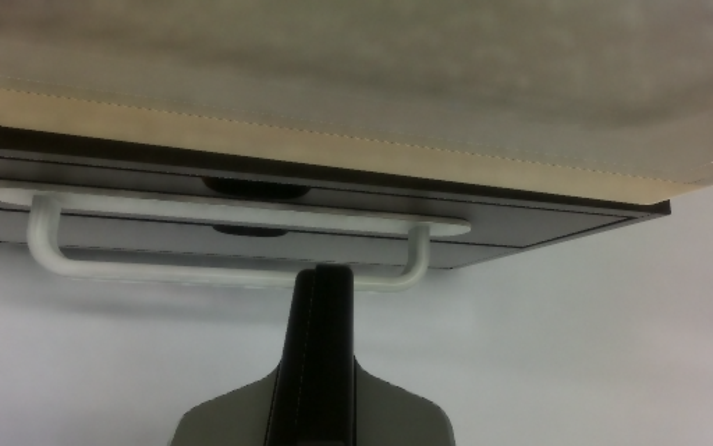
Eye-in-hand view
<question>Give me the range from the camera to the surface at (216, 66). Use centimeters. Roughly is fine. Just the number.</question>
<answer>10</answer>
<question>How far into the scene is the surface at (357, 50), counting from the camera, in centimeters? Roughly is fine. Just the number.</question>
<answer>10</answer>
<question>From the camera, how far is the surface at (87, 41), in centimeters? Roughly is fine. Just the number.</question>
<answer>10</answer>
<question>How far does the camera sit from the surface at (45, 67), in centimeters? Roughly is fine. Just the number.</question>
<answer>11</answer>
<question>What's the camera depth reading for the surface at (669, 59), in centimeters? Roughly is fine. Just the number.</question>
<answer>10</answer>
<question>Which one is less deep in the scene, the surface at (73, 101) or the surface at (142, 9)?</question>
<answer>surface at (142, 9)</answer>
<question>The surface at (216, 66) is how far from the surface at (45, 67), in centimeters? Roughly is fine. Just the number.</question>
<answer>4</answer>
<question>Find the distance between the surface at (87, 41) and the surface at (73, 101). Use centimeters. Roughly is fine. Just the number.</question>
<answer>4</answer>
